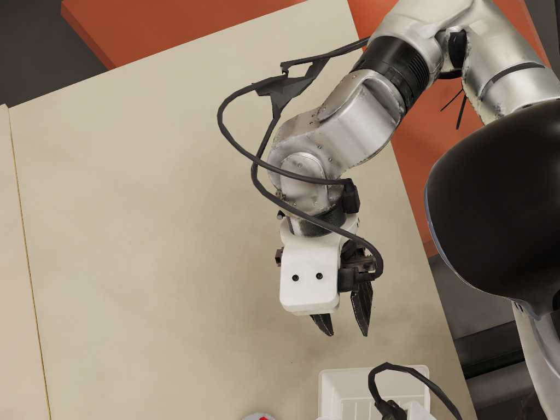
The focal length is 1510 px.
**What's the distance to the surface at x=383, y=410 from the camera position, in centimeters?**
That's 120 cm.

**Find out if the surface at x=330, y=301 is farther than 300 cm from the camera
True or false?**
False

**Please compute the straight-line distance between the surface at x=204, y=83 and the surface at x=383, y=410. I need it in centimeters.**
Around 56 cm.

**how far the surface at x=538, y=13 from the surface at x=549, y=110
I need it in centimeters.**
Best guess: 168 cm.

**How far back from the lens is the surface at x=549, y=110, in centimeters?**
Maybe 91 cm.

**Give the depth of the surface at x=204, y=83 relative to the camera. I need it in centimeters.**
About 164 cm from the camera.

